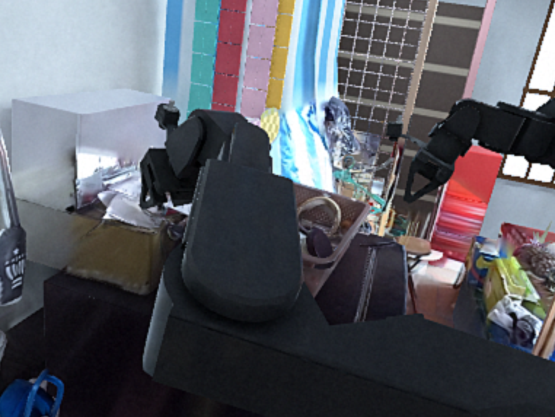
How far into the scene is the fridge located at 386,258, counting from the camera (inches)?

About 37.4 inches

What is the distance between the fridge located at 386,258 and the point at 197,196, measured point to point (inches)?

About 26.3 inches

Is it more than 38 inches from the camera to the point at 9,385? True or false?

False

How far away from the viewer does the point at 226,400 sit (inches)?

About 12.0 inches

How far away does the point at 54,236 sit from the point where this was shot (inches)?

About 27.6 inches

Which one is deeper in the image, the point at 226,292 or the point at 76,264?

The point at 76,264

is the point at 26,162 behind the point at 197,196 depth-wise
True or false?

True

